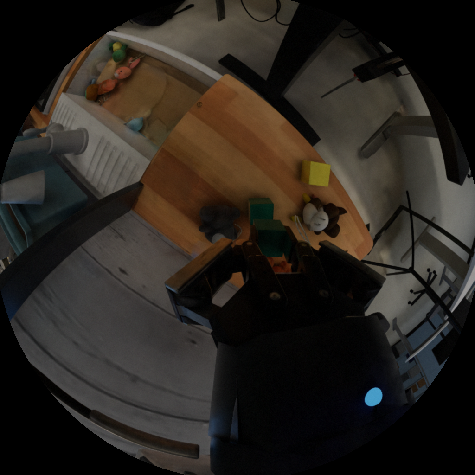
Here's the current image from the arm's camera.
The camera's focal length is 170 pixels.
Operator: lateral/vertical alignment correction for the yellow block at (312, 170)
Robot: 6.0 cm to the right, 6.3 cm up
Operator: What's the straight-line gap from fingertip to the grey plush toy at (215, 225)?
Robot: Approx. 7.5 cm
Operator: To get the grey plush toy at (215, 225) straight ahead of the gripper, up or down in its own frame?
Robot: Down
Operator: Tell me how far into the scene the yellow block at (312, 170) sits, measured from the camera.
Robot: Approx. 17.8 cm
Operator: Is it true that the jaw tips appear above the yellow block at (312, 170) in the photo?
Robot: No
